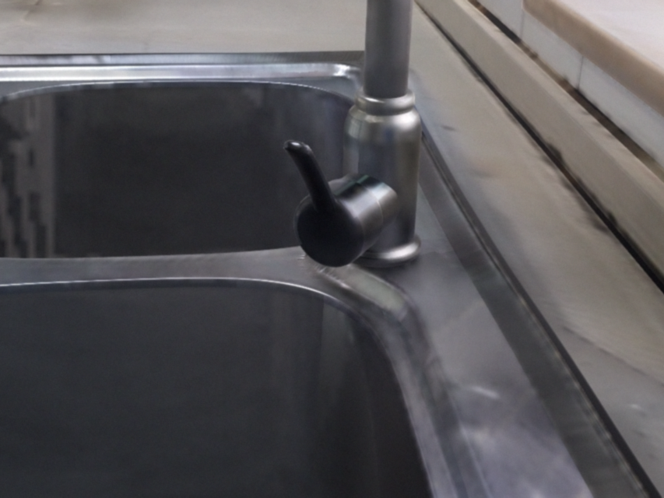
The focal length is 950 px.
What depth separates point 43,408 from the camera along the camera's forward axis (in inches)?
21.76

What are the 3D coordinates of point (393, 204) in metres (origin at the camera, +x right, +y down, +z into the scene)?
(0.033, -0.024, 0.510)

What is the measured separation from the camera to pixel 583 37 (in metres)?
0.667

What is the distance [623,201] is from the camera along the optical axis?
0.562 metres

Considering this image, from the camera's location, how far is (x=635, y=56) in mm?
584

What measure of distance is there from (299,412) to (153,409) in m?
0.086

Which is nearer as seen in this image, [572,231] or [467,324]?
[467,324]

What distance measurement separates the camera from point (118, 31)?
3.242 feet

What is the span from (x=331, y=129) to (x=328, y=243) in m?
0.399

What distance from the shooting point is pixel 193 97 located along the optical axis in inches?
34.72

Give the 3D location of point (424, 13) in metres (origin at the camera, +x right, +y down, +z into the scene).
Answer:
(0.106, -0.270, 1.093)

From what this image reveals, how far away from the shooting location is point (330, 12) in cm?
109.0

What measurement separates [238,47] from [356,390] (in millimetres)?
520

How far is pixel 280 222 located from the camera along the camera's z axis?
0.934 metres

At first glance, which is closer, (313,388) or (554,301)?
(554,301)

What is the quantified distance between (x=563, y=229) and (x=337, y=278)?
0.480 feet

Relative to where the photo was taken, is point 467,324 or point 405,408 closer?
point 405,408

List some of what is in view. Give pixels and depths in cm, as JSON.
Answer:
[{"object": "tap lever", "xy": [339, 207], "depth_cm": 47.5}]
